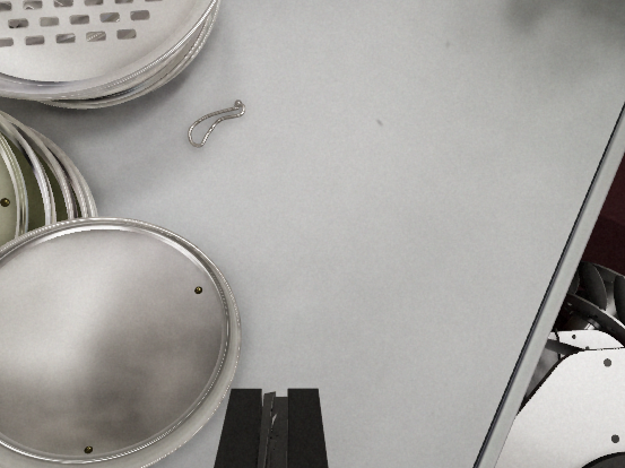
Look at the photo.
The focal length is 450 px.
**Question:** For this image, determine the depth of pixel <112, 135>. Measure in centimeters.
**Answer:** 27.3 cm.

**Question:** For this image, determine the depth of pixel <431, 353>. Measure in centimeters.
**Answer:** 27.6 cm.

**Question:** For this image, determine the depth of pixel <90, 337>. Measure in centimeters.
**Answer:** 23.0 cm.

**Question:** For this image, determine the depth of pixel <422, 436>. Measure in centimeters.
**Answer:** 27.2 cm.

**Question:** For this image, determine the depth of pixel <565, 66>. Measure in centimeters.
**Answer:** 29.1 cm.

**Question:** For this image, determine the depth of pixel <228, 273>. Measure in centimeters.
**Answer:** 27.2 cm.

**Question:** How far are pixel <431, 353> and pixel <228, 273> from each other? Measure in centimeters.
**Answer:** 13.2 cm.

